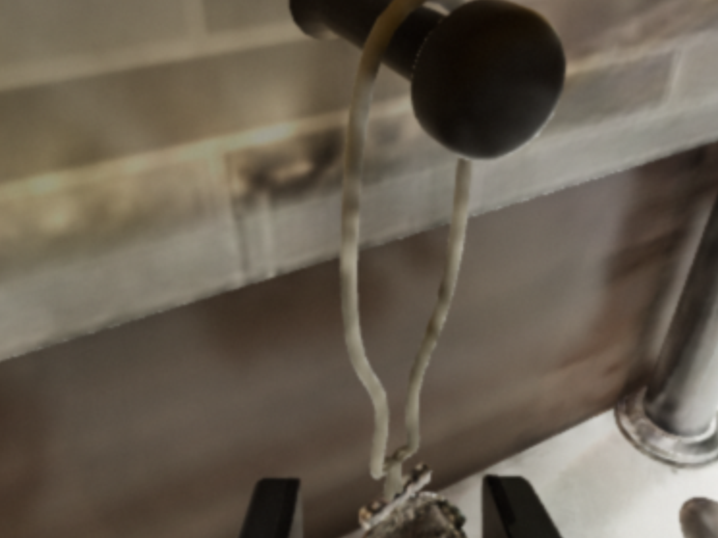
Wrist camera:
Taking depth into account, pixel (145, 186) and pixel (190, 511) are 12.3 centimeters apart.
Taking depth into account, pixel (441, 215) and pixel (524, 0) are 4.5 centimeters apart.
Taking depth into account, pixel (93, 355) and pixel (109, 400) are 1.5 centimeters apart.
The depth of pixel (441, 215) is 14.1 centimeters.
Pixel (109, 400) appears at a camera distance of 15.7 centimeters.
Of the pair pixel (487, 322) and pixel (93, 355), the one farther out is pixel (487, 322).
From the lens, pixel (190, 511) is about 19.4 centimeters away.
